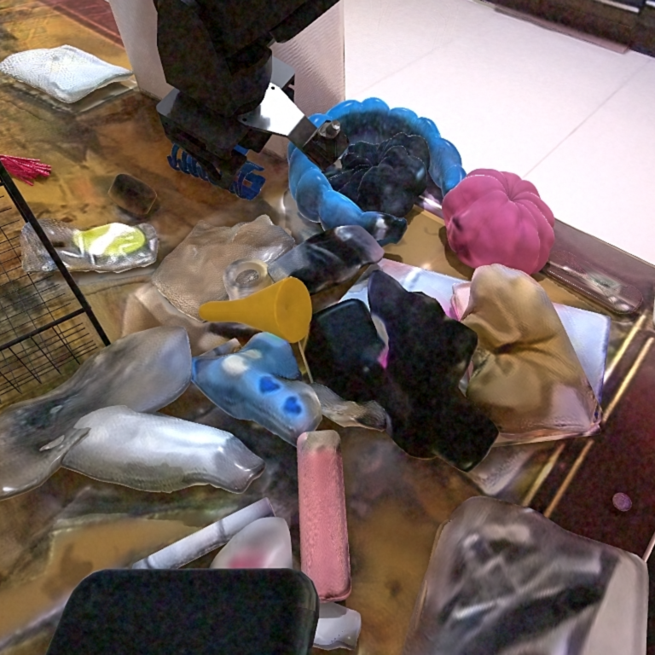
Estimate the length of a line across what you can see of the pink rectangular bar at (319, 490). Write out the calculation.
Real span ≈ 9.4 cm
Edge pixels: (315, 430), (328, 601)
Apparent span = √((328 - 315)² + (601 - 430)²) = 171 px
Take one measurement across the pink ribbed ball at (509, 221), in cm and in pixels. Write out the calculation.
Real span ≈ 10.0 cm
Edge pixels: (442, 213), (553, 227)
Apparent span = √((553 - 442)² + (227 - 213)²) = 112 px
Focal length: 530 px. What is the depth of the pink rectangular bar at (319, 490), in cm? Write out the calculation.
Distance = focal length · real span / apparent span = 530 · 9.4 / 171 = 29.1 cm
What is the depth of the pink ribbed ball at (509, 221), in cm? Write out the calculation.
Distance = focal length · real span / apparent span = 530 · 10.0 / 112 = 47.3 cm
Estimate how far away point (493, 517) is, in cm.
29.6
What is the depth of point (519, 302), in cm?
39.2
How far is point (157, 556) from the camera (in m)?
0.304
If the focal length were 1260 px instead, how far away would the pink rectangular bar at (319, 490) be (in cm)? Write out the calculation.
Distance = focal length · real span / apparent span = 1260 · 9.4 / 171 = 69.3 cm
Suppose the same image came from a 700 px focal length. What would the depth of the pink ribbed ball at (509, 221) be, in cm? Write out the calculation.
Distance = focal length · real span / apparent span = 700 · 10.0 / 112 = 62.5 cm
